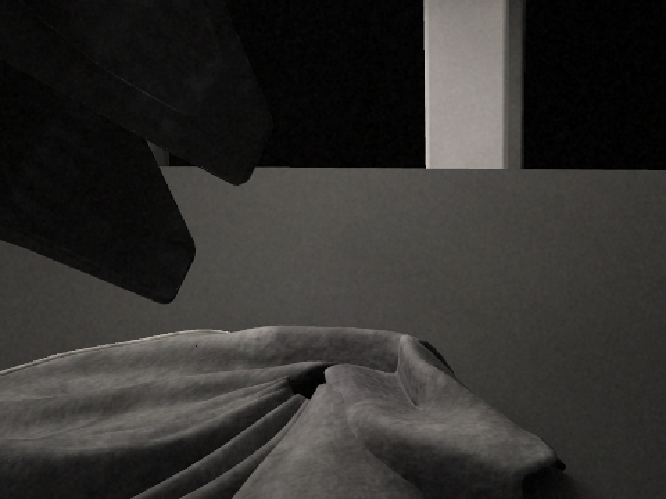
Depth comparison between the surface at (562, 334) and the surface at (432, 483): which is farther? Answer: surface at (562, 334)
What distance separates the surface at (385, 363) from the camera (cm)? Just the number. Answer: 50.3
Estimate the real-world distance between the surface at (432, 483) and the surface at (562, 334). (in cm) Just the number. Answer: 13.9
